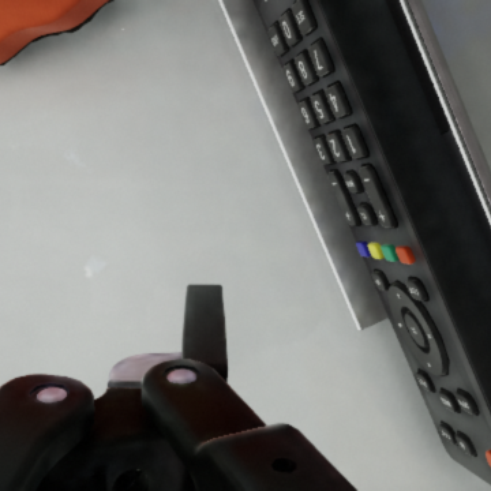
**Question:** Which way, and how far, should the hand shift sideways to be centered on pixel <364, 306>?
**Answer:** Right 17 mm

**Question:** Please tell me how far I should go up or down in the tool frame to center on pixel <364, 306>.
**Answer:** Down 30 mm

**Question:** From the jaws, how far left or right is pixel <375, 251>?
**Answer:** Right 15 mm

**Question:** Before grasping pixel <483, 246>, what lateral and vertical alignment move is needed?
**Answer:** Right 37 mm / up 4 mm

